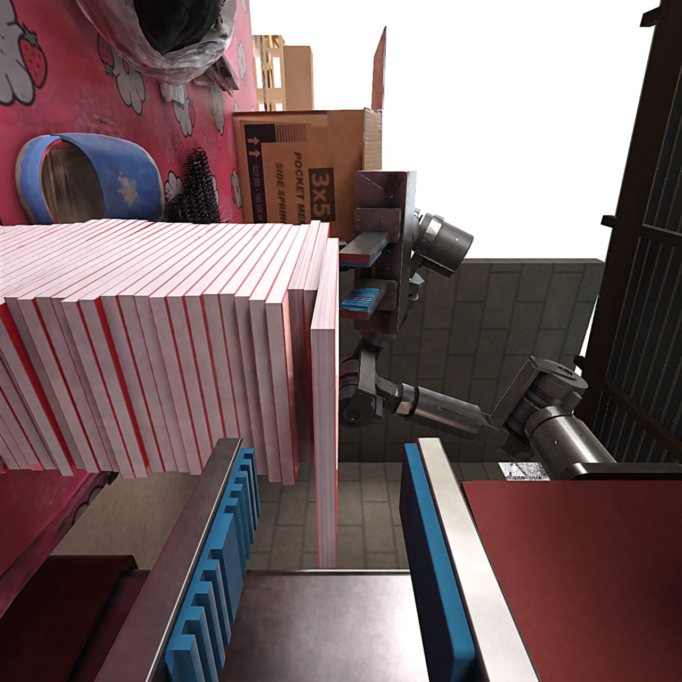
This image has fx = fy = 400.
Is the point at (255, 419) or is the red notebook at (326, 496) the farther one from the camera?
the point at (255, 419)
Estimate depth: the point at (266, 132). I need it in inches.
31 in
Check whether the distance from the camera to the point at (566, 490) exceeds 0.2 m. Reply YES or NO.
YES
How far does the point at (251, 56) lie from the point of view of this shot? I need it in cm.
94 cm
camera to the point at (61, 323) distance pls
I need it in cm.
14 cm
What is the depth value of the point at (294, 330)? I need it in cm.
14 cm
